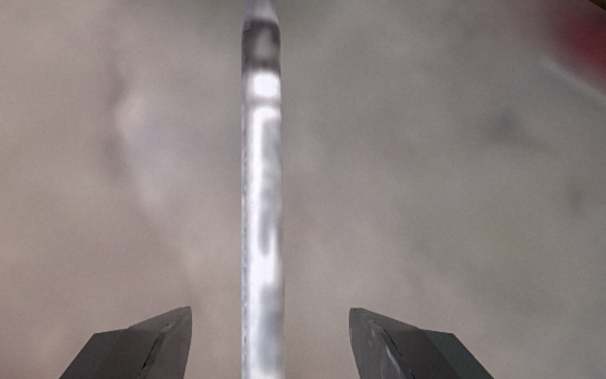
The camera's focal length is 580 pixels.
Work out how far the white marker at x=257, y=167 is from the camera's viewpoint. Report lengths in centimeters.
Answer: 14.2 cm
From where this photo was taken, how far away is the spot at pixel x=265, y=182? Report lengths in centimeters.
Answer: 14.2 cm
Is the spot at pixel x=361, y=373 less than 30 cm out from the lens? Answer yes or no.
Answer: Yes
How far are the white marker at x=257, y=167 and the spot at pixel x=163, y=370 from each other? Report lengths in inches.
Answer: 2.4 in
